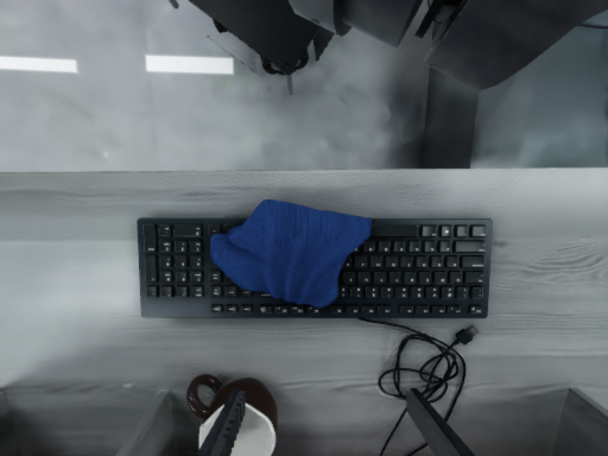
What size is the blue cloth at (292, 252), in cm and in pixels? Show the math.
True size ≈ 16.0 cm
Edge pixels: (210, 237), (344, 263)
Size in pixels = √((344 − 210)² + (263 − 237)²) = 136 px
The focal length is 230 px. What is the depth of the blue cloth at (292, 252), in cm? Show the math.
Distance from the camera = focal length × true size / size in pixels = 230 × 16.0 / 136 = 27.1 cm
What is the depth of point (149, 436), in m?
0.305
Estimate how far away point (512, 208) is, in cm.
29.8
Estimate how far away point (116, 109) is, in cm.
94.7
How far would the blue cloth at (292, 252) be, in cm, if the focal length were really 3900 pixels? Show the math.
Distance from the camera = focal length × true size / size in pixels = 3900 × 16.0 / 136 = 458.8 cm
